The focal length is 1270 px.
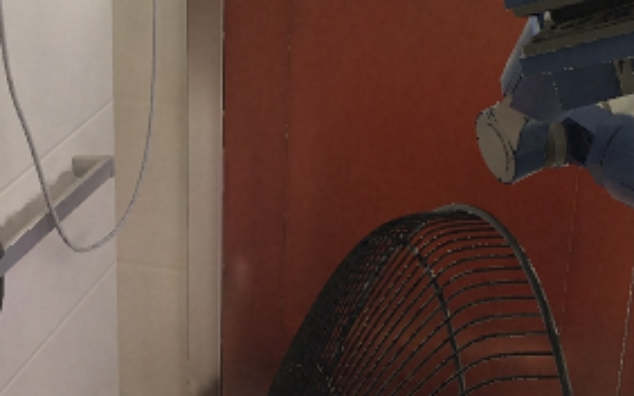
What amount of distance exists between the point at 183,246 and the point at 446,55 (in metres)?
0.595

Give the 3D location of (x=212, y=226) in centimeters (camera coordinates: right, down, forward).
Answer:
(-17.6, 4.7, 219.9)

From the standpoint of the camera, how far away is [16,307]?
1.923 m

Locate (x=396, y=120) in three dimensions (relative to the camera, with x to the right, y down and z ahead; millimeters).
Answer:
(128, -125, 2041)

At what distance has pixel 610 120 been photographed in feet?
3.040

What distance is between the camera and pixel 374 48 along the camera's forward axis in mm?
2001

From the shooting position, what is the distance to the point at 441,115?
201.9cm

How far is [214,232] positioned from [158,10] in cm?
39.1

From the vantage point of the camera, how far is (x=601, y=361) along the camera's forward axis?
212.7cm

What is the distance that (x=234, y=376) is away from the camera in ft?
7.593

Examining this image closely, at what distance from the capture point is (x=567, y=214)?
203.3cm

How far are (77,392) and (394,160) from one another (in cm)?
66.0

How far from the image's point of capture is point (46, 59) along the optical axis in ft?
6.226

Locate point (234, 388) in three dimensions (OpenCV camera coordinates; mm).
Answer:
(-144, 338, 2324)

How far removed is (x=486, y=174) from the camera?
204.0 centimetres
